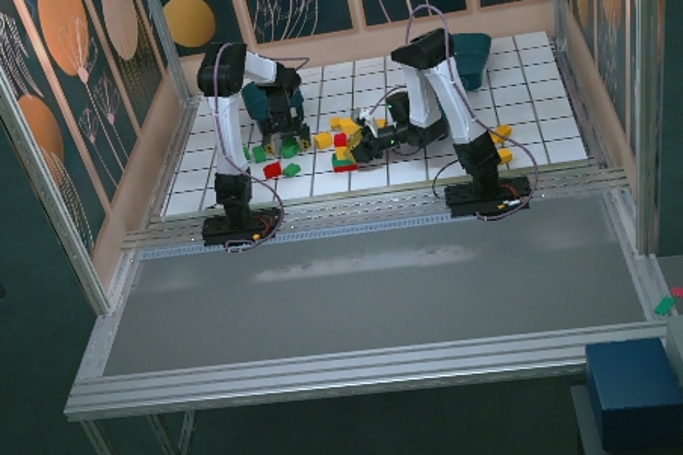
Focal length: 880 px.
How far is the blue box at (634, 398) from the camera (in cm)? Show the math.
Actual size ≈ 18.6 cm
Opposite edges: (629, 340), (640, 448)
Size in the image = √((640 − 629)² + (448 − 340)²) = 109 px
Distance from the camera = focal length × actual size / size in the image = 880 × 18.6 / 109 = 150.2 cm
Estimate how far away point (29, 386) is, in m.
3.047
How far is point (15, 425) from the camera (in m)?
2.908
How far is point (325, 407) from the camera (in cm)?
269.5
